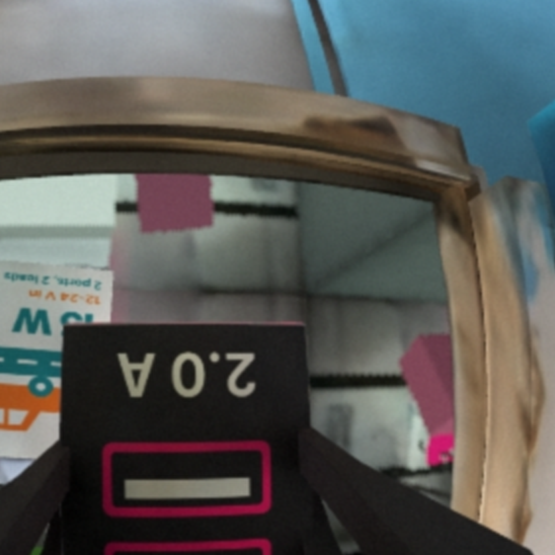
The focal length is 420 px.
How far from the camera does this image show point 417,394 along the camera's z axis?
227mm

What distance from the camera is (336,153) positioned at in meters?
0.182

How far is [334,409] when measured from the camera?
336mm

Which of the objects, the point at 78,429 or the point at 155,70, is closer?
the point at 78,429

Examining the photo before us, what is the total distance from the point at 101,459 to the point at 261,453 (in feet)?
0.127

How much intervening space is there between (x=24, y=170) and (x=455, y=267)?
21.1cm

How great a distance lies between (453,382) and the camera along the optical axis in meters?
0.198

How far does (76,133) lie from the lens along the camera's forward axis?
151 mm

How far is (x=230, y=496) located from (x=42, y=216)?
0.182 m

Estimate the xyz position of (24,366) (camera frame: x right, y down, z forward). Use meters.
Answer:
(-0.148, 0.049, 0.211)

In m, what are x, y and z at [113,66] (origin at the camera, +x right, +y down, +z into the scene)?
(-0.185, -0.272, 0.453)

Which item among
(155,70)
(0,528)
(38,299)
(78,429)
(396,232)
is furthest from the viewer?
(155,70)

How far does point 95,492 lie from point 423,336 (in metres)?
0.194

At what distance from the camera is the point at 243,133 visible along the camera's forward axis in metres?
0.168

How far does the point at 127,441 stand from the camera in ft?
0.287

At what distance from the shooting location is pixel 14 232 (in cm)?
21.3

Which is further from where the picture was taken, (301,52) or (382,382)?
(301,52)

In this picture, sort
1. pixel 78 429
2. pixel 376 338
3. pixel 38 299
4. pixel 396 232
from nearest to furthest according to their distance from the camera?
pixel 78 429 → pixel 38 299 → pixel 396 232 → pixel 376 338

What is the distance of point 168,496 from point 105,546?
0.020m

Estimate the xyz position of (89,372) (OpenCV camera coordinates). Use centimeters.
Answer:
(-4.5, 2.2, 9.1)

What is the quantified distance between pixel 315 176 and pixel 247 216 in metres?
0.050

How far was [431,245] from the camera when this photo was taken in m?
0.226

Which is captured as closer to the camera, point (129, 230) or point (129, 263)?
point (129, 230)
